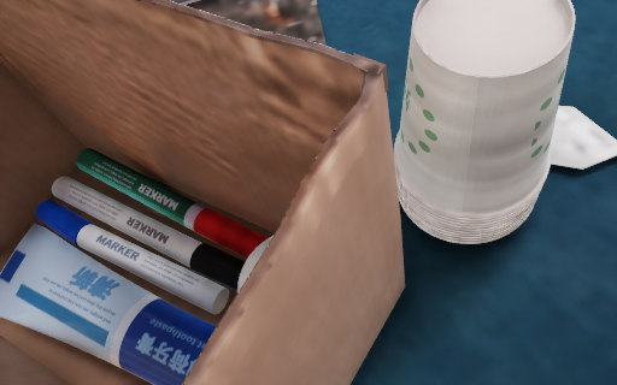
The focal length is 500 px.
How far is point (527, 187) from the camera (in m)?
0.220
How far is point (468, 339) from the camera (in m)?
0.234
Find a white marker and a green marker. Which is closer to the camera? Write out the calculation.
White marker: at (139, 264), depth ≈ 26.7 cm
Green marker: at (97, 167), depth ≈ 30.5 cm
Comparison: 26.7 < 30.5
Closer to the camera: white marker
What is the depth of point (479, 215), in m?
0.227
